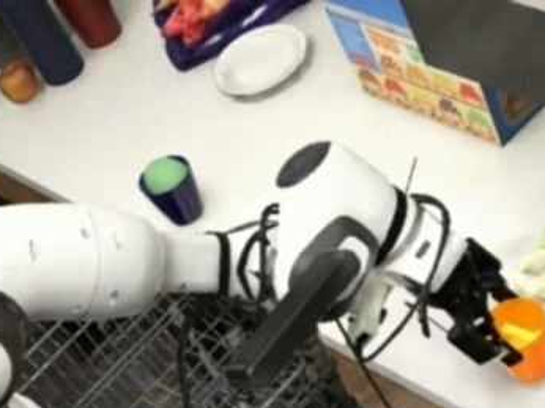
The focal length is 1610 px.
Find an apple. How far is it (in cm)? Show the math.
Location: (14, 79)
Opposite edges: (4, 67), (33, 97)
Span in pixels = sqrt((33 - 4)^2 + (97 - 67)^2) = 42 px
Real span: about 6.6 cm
Depth = focal length * real span / span in pixels = 1610 * 6.6 / 42 = 253.0 cm
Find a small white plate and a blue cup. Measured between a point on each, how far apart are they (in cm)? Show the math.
Small white plate: pixel (271, 49), depth: about 247.6 cm
Blue cup: pixel (183, 199), depth: about 224.1 cm
Difference across the image: about 27.6 cm
Depth difference = 247.6 - 224.1 = 23.5 cm
Total distance = sqrt(difference across the image^2 + depth difference^2) = sqrt(27.6^2 + 23.5^2) = 36.2 cm
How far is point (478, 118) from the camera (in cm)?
215.6
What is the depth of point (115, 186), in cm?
240.0
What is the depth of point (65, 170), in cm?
246.7
